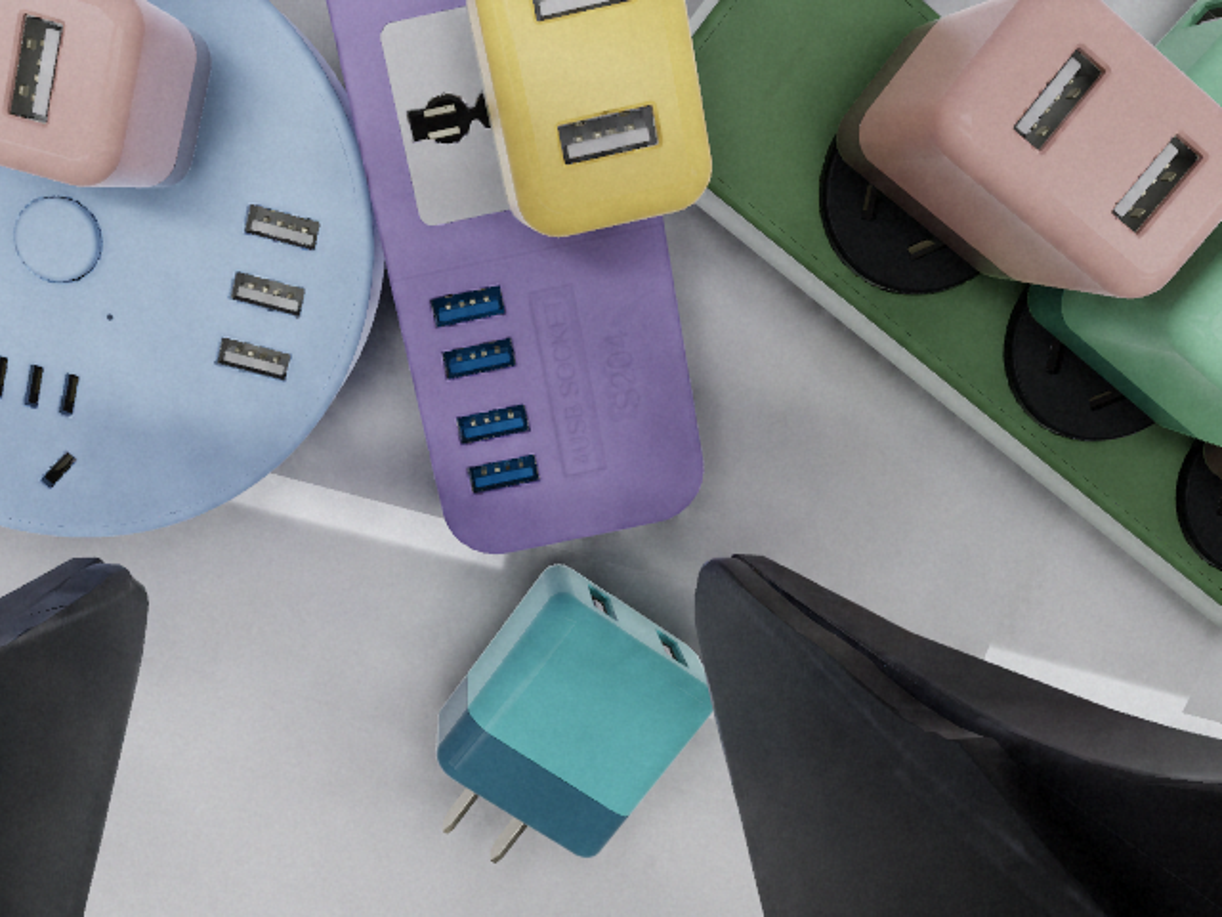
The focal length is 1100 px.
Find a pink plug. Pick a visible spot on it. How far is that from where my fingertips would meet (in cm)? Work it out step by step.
Where the fingertips would meet: at (422, 543), depth ≈ 14.2 cm
Pink plug: at (1045, 107), depth ≈ 14.5 cm
Ahead = object depth − fingertip depth = 14.5 − 14.2 = 0.3 cm
Right of the fingertips ≈ 8.2 cm
Down from the fingertips ≈ -5.7 cm
Distance = √(ahead² + right² + down²) = √(0.3² + 8.2² + (-5.7)²) = 10.0 cm
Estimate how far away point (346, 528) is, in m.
0.236
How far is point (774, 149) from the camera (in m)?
0.190
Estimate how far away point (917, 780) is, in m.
0.090
